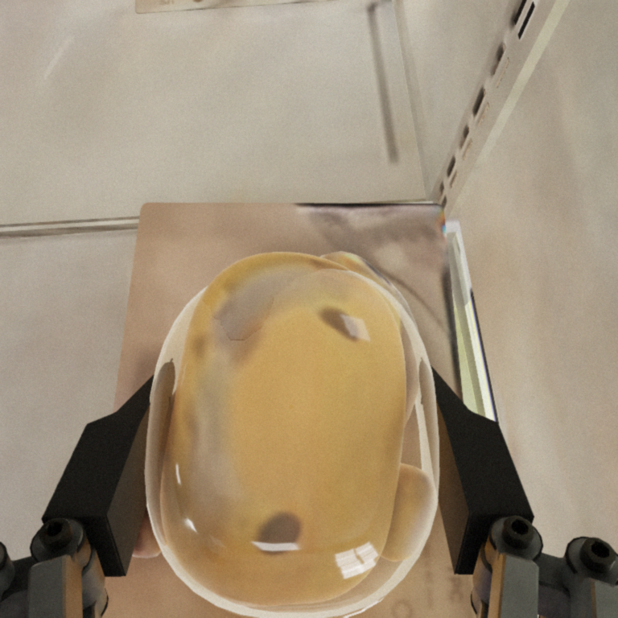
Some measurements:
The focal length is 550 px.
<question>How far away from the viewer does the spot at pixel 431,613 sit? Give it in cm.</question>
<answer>About 17.0 cm.</answer>
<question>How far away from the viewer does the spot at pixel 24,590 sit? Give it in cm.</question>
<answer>About 10.0 cm.</answer>
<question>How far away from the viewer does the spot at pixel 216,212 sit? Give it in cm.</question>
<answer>About 22.3 cm.</answer>
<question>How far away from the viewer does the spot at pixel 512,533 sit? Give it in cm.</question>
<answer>About 9.9 cm.</answer>
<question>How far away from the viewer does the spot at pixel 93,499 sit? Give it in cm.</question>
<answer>About 11.0 cm.</answer>
